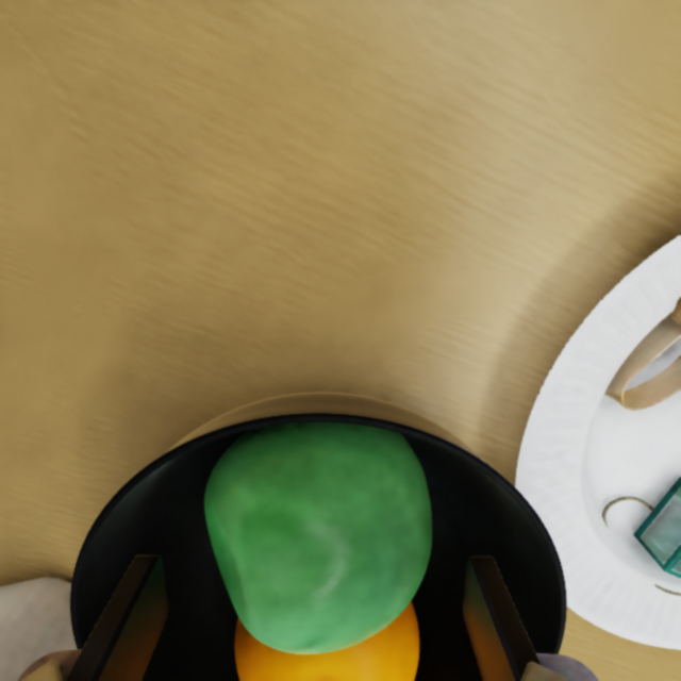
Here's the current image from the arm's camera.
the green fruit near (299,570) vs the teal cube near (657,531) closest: The green fruit.
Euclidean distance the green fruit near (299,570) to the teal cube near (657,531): 18.9 cm.
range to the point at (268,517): 12.9 cm.
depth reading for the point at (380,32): 16.8 cm.
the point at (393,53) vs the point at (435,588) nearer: The point at (393,53).
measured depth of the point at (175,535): 21.0 cm.
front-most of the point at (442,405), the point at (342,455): The point at (342,455).
